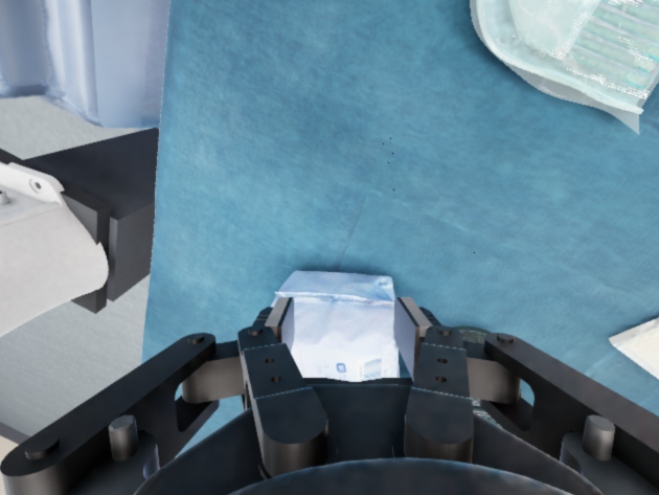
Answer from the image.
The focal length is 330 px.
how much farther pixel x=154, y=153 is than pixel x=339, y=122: 254mm
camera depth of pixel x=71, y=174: 408mm
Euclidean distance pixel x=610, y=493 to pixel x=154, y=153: 590mm
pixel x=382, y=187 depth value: 279mm
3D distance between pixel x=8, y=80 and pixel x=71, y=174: 115mm
